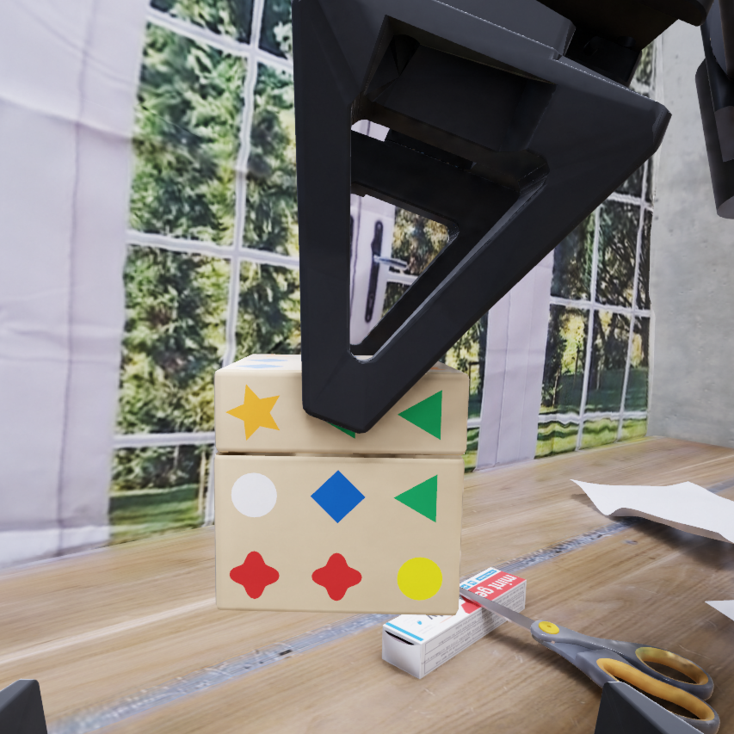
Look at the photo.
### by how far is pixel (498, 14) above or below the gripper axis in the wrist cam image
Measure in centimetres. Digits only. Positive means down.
-10.8

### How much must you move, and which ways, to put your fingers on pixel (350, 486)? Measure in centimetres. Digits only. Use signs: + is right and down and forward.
(0.6, -2.0, 4.0)

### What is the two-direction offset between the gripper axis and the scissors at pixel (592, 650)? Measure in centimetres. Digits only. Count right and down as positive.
(18.3, 21.7)

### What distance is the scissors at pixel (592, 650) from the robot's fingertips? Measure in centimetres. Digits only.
38.3

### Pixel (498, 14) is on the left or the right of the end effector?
right

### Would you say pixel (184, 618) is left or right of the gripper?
left

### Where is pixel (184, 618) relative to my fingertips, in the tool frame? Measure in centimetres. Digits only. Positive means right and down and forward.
(-11.3, 24.9, 33.4)

